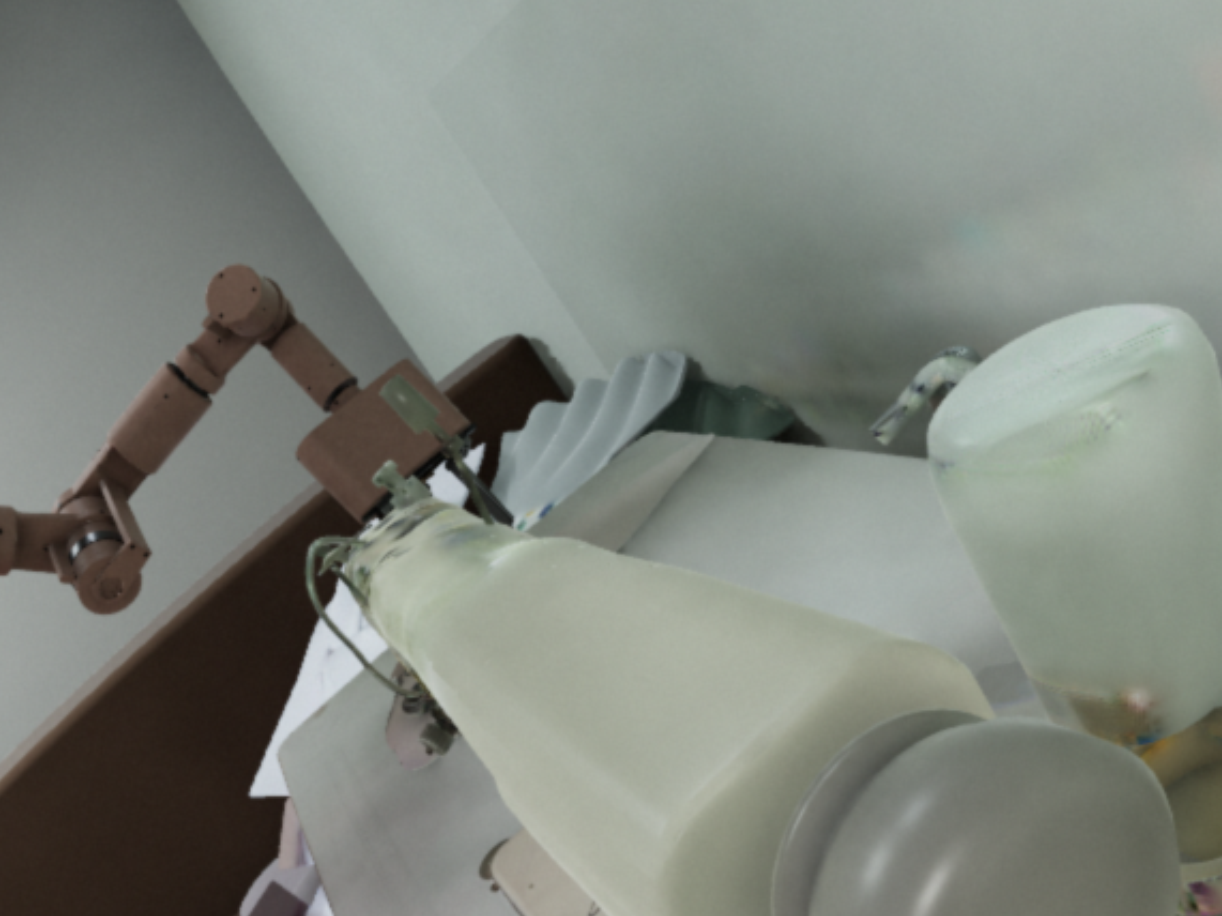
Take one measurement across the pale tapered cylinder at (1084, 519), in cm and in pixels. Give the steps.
True size ≈ 17.6 cm
Endpoints: (1024, 333), (1156, 740)
Size in the image = √((1156 − 1024)² + (740 − 333)²) = 428 px
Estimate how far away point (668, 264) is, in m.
1.402
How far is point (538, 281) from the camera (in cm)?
178.9
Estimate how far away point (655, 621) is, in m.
0.303
